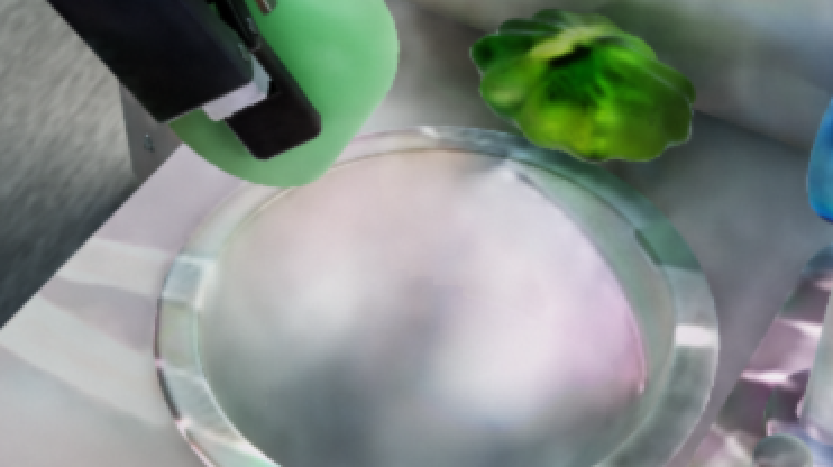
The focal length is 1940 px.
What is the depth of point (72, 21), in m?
0.46
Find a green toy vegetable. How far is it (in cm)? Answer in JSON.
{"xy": [544, 86], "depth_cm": 61.3}
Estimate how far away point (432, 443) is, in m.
0.63
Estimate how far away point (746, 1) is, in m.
0.61
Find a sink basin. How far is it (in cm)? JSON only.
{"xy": [373, 403], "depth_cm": 63.6}
